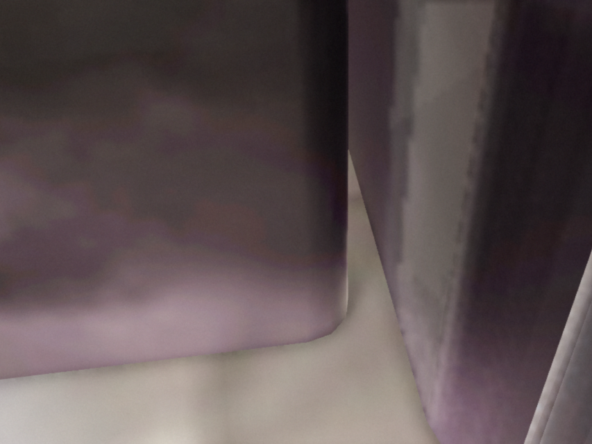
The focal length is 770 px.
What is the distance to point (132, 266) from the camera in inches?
7.77

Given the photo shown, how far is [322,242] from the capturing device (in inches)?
7.94

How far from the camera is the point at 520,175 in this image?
13.3cm

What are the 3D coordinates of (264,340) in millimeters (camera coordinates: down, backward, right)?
(35, -227, -9)

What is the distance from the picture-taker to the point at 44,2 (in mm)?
143

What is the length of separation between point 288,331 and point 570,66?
130 millimetres

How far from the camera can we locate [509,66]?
12.2 cm

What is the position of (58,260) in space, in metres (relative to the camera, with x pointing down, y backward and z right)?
(0.010, -0.192, -0.059)

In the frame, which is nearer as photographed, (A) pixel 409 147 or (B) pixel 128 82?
(B) pixel 128 82

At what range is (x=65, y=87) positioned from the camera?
0.514ft

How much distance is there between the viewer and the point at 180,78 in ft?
0.520

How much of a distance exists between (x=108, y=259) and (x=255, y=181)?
0.146ft

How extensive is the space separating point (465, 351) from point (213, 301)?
72mm

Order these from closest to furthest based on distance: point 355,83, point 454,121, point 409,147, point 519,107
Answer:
point 519,107 → point 454,121 → point 409,147 → point 355,83

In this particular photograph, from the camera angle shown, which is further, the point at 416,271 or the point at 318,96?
the point at 416,271

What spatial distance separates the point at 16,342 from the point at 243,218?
0.077 meters

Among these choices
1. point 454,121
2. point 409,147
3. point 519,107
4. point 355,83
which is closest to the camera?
point 519,107

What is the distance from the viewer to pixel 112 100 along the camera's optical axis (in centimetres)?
16.0

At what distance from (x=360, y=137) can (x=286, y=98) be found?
10.0cm

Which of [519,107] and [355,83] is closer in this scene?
[519,107]

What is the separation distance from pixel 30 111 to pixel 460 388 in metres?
0.116

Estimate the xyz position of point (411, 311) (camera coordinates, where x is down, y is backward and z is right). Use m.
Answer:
(0.025, -0.212, 0.032)

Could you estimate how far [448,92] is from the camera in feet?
0.497
